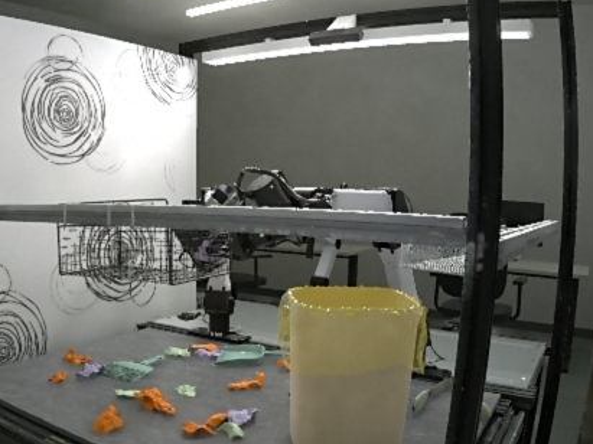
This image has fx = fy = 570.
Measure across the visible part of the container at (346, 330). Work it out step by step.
Real span ~ 24.4 cm
Edges: (278, 330), (426, 330)
Span in the image = 426 - 278 = 148 px
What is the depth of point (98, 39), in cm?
161.7
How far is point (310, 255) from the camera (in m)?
2.15
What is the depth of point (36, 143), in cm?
149.5
